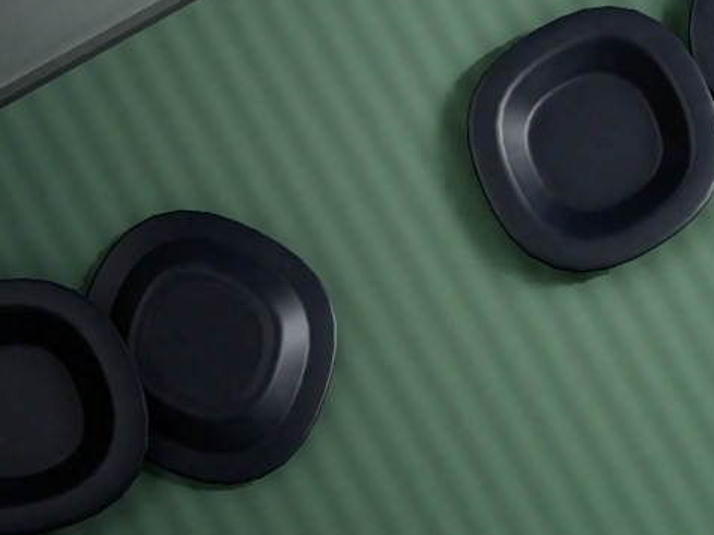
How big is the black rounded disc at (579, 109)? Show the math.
Actual span ≈ 6.3 cm
Endpoints: (539, 27), (650, 250)
Span in pixels = √((650 - 539)² + (250 - 27)²) = 249 px
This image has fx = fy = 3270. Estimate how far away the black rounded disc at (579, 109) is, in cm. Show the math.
Distance = focal length · actual span / span in pixels = 3270 · 6.3 / 249 = 82.7 cm
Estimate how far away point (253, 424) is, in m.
0.780
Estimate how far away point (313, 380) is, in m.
0.787
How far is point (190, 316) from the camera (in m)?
0.784
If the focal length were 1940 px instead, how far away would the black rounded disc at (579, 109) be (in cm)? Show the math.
Distance = focal length · actual span / span in pixels = 1940 · 6.3 / 249 = 49.1 cm
